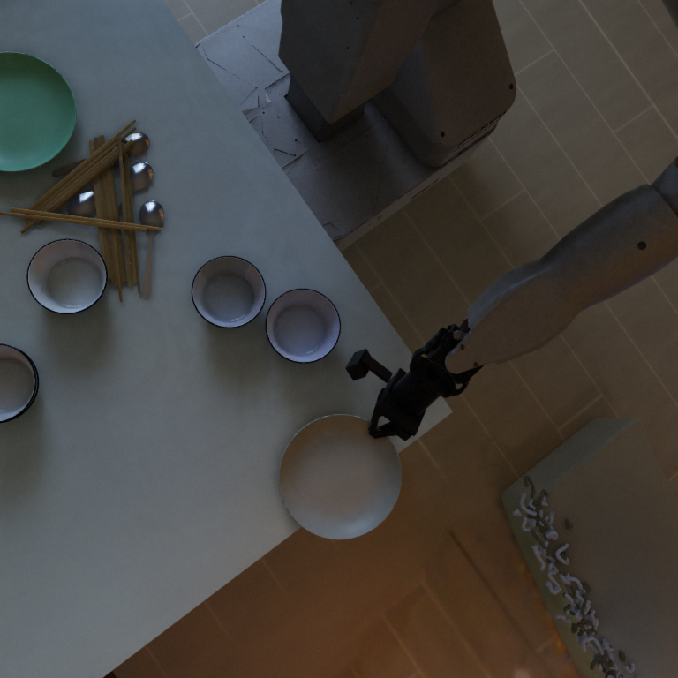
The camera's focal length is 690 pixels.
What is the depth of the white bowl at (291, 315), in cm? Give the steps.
Physical size ≈ 11.7 cm
Opposite edges: (276, 299), (330, 353)
Size in the image = √((330 - 276)² + (353 - 299)²) = 76 px
Depth = focal length · physical size / size in the image = 690 · 11.7 / 76 = 106.2 cm
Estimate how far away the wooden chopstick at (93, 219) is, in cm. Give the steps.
Physical size ≈ 23.2 cm
Opposite edges: (10, 209), (163, 229)
Size in the image = √((163 - 10)² + (229 - 209)²) = 154 px
Depth = focal length · physical size / size in the image = 690 · 23.2 / 154 = 103.9 cm
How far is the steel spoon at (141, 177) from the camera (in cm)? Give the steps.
Physical size ≈ 4.5 cm
Opposite edges: (141, 161), (141, 188)
Size in the image = 188 - 161 = 27 px
Depth = focal length · physical size / size in the image = 690 · 4.5 / 27 = 115.0 cm
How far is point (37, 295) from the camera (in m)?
1.01
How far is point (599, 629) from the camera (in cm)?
145.1
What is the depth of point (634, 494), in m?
1.50
